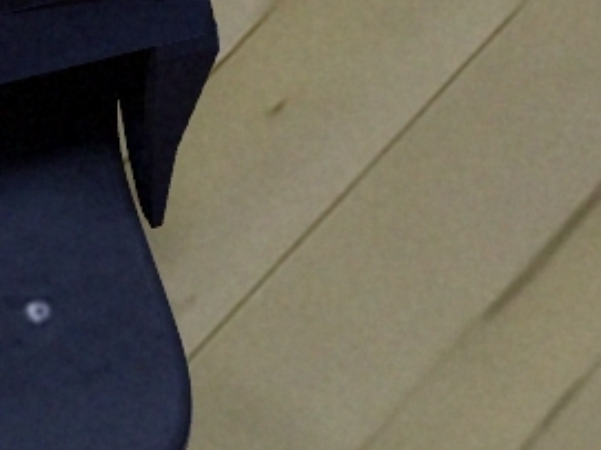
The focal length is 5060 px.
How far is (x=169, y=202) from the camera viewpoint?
161.5cm

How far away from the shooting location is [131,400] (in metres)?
1.47

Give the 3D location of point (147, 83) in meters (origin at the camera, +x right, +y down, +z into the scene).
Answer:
(-0.044, -0.041, 1.469)

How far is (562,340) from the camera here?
1593 mm

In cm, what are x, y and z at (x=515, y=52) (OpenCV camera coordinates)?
(7.0, -5.7, 165.3)

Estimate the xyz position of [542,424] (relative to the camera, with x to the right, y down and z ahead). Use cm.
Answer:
(7.5, 6.2, 157.6)

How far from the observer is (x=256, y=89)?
5.380 ft

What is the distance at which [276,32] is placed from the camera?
1.65m

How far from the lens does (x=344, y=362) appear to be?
1585mm

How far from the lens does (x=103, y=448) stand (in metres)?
1.46

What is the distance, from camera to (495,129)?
1636mm

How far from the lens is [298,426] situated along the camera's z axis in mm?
1572
